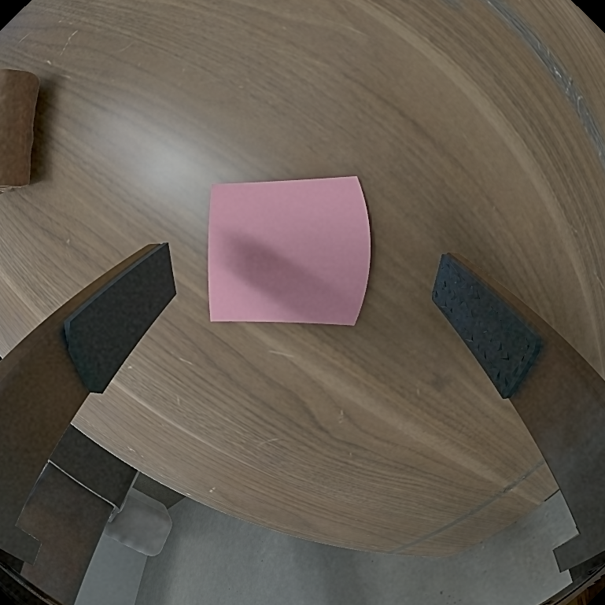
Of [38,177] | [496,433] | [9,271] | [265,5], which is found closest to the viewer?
[265,5]

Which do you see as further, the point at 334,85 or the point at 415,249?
the point at 415,249

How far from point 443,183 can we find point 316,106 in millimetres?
71

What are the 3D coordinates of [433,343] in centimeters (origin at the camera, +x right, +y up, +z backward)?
(7.8, -2.4, -15.4)

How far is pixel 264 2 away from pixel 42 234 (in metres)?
0.191

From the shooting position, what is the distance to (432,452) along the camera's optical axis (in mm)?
195

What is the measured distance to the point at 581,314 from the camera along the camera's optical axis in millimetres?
146

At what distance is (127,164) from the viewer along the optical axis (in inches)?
4.59

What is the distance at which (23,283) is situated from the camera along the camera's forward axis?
141mm

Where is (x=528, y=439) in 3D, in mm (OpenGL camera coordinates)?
(231, -137, -199)

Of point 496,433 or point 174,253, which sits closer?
point 174,253

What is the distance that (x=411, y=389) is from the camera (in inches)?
6.60

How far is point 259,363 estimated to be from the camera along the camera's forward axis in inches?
6.30

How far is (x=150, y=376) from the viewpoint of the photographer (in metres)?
0.166

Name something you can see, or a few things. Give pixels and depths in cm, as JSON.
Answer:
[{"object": "pink sticky note", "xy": [286, 234], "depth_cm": 12.7}, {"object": "tan bandage wrap", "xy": [20, 160], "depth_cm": 9.0}]

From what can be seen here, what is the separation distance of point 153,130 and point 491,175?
6.92 inches

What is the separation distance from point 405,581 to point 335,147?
2.498ft

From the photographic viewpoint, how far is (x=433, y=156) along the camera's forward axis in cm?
11.5
